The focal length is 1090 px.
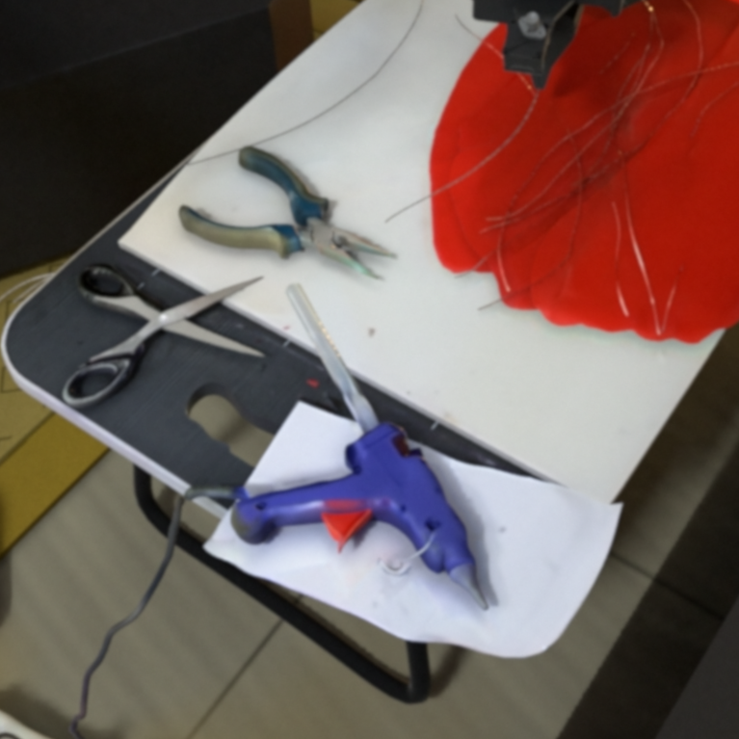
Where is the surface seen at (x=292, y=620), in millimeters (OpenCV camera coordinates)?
(-62, 201, 869)

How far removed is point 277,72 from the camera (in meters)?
1.053

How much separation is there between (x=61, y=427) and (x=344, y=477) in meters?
0.453

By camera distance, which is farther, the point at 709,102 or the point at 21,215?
the point at 21,215

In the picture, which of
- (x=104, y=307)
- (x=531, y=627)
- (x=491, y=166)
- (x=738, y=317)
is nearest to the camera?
(x=531, y=627)

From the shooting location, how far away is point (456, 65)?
2.919ft

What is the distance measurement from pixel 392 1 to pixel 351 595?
559 millimetres

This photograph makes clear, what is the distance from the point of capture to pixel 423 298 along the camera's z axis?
742 mm

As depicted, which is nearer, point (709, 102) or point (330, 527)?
point (330, 527)

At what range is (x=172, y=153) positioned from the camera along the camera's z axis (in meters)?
1.072

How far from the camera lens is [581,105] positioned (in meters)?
0.845

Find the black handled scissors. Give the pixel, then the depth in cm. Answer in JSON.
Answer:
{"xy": [136, 300], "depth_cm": 75.0}

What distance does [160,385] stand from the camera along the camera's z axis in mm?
716

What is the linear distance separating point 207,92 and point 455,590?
60.8 cm

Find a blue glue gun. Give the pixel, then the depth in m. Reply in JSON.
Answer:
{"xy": [372, 495], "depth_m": 0.629}

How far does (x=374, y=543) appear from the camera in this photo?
63.6 centimetres

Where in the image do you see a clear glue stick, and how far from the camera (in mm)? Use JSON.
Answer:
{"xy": [306, 320], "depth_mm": 718}

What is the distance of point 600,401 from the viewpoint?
26.93 inches

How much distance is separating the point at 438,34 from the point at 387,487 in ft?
1.495

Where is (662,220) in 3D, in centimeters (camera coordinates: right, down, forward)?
(20.5, -10.4, 76.5)
